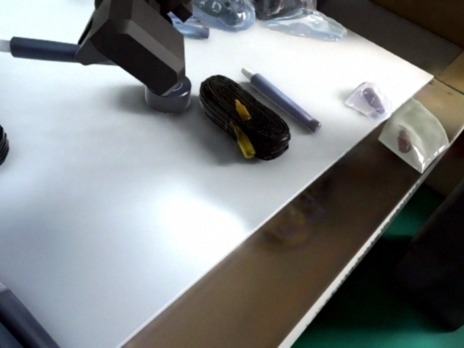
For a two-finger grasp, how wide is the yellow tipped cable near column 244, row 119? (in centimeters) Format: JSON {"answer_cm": 4.8}
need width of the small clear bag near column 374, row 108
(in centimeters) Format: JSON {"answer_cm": 5.4}
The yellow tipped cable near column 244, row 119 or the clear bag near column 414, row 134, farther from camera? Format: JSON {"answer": "clear bag"}
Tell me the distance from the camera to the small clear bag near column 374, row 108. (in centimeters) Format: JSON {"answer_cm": 50.0}
